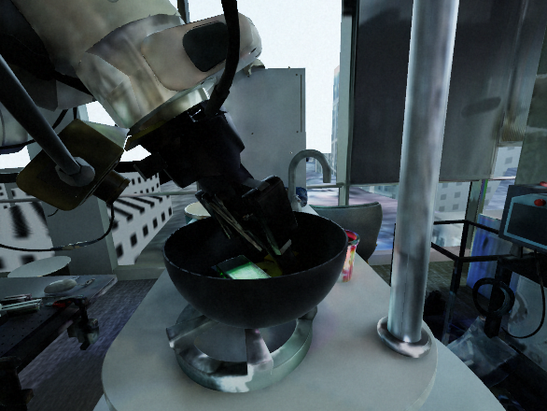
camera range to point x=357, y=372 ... 19 cm.
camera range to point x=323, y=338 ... 22 cm.
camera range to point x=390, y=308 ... 21 cm.
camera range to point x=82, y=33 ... 13 cm.
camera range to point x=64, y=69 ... 17 cm.
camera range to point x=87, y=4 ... 13 cm.
